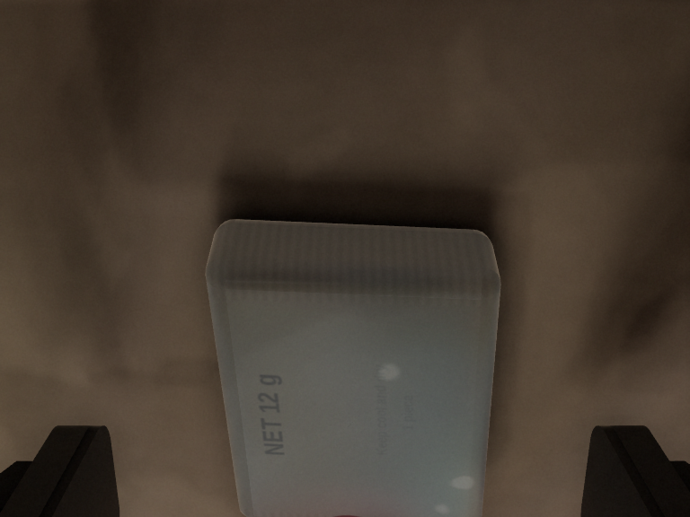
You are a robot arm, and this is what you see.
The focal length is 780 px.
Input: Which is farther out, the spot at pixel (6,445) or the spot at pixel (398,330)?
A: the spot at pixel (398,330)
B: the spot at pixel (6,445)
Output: B
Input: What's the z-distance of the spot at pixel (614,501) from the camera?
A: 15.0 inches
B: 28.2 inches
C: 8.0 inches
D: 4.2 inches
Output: D
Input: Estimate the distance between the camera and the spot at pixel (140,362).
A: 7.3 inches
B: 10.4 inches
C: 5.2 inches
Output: C
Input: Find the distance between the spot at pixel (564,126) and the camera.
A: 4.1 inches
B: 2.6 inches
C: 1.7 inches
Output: A
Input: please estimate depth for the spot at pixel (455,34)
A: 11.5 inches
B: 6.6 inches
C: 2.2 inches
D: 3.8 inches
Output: D
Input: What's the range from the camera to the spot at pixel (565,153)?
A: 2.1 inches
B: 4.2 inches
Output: B
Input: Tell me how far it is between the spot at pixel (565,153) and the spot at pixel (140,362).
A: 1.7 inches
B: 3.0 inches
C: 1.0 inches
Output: B
